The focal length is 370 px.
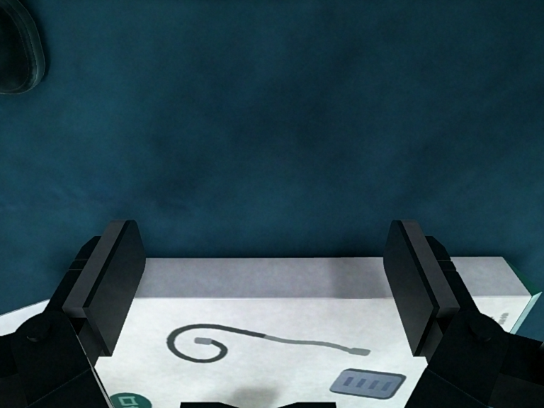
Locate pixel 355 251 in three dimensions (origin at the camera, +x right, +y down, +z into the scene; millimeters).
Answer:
(37, 21, 160)

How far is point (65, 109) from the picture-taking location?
122 millimetres

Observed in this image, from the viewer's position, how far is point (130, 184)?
0.139 m

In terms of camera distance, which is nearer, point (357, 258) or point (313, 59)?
point (313, 59)

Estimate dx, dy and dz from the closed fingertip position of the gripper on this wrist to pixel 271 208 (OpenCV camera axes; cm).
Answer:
(0.3, -0.7, 1.5)

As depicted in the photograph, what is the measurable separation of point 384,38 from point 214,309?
0.114 meters

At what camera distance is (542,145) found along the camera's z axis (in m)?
0.130

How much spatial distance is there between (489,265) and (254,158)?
11.1 centimetres

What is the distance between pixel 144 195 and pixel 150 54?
0.177ft

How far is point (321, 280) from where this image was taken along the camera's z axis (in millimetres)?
151

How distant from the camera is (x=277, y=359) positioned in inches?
6.62

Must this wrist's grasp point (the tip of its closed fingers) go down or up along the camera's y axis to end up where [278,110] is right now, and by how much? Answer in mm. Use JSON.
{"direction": "up", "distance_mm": 40}

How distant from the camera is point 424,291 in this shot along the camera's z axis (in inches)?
3.77

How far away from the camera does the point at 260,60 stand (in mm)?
113

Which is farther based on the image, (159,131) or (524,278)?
(524,278)

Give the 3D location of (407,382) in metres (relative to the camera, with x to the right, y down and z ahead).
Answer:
(0.067, 0.087, 0.180)

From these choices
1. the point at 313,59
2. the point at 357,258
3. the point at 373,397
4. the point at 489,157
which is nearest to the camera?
the point at 313,59

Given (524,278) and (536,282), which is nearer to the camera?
(524,278)

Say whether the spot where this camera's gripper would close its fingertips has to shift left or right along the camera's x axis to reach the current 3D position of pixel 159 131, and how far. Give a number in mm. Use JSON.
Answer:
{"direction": "left", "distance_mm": 36}

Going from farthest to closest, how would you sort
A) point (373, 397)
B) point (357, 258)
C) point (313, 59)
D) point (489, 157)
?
point (373, 397) → point (357, 258) → point (489, 157) → point (313, 59)

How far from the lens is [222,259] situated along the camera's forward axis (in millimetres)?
161

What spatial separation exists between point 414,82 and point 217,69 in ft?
0.205

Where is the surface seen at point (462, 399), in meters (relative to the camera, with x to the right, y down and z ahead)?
(0.035, 0.036, 0.067)

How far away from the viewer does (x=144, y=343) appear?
16.1 centimetres

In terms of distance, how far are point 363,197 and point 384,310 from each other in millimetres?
46

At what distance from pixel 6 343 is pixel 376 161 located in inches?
4.79

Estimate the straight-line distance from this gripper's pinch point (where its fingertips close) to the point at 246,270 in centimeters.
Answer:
3.2
